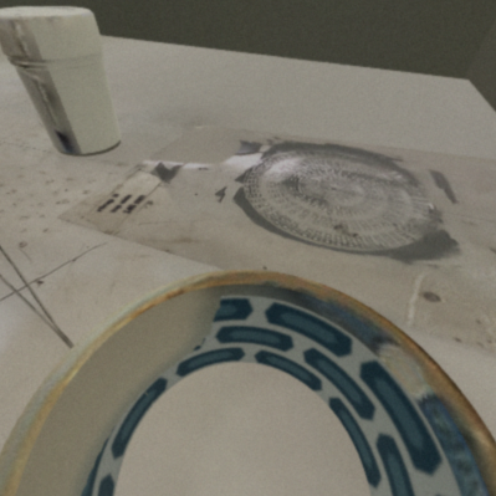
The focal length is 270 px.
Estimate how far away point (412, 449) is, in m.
0.065
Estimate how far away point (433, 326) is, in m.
0.128
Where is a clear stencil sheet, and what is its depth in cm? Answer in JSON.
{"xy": [476, 269], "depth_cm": 15.5}
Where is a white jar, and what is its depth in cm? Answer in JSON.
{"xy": [86, 123], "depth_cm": 21.7}
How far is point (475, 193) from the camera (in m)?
0.213
